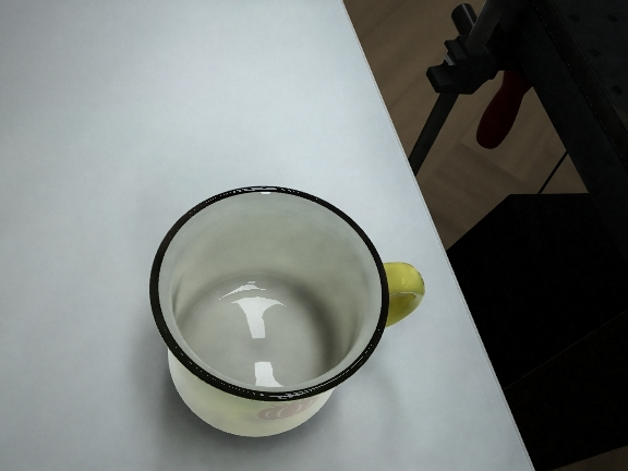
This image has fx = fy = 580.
Along the viewing direction, how far away is the yellow mug at x=297, y=272?
Answer: It's about 12.3 in away.
camera to the spot at pixel x=110, y=72 distance pls
Answer: About 15.6 in.
Can you tell me which is farther away, the spot at pixel x=310, y=4 or the spot at pixel x=593, y=143?
Answer: The spot at pixel x=310, y=4, I'd say.
Where along the depth axis is the spot at pixel x=282, y=166, counting from the camera?
Answer: Estimated at 15.0 in.
The spot at pixel x=243, y=265 is how far from the camera?
Answer: 12.2 in from the camera.
